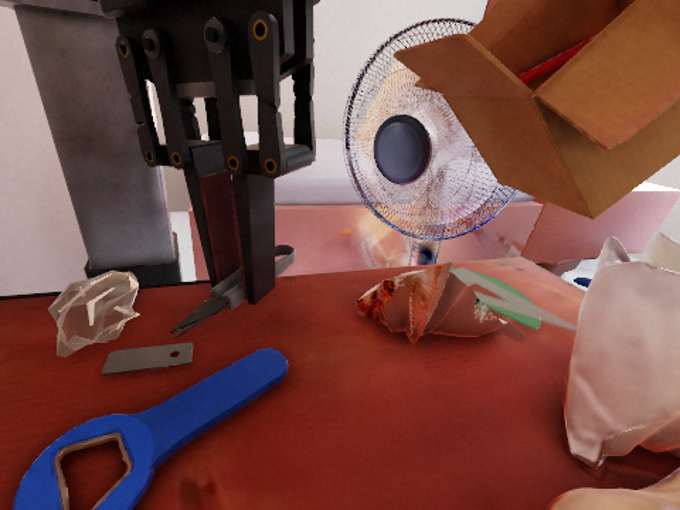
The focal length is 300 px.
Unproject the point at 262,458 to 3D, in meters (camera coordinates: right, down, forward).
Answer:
(-0.037, 0.094, 0.138)

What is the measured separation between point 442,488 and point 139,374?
16.6cm

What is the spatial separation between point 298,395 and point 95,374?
0.382 feet

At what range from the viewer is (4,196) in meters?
0.869

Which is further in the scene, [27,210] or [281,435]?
[27,210]

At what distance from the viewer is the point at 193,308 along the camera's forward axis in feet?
0.725

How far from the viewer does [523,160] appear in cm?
22.5

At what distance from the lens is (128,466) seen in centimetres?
11.9

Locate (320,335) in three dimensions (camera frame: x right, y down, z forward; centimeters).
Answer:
(-1.6, 5.7, 21.7)

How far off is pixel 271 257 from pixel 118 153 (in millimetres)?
447

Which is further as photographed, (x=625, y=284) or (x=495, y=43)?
(x=495, y=43)

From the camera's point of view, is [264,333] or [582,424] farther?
[264,333]

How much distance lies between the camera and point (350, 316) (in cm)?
24.0

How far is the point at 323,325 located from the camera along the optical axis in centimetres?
22.6

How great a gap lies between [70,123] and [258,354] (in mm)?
483

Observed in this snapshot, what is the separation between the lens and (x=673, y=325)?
146mm

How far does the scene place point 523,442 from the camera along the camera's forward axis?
0.169 meters
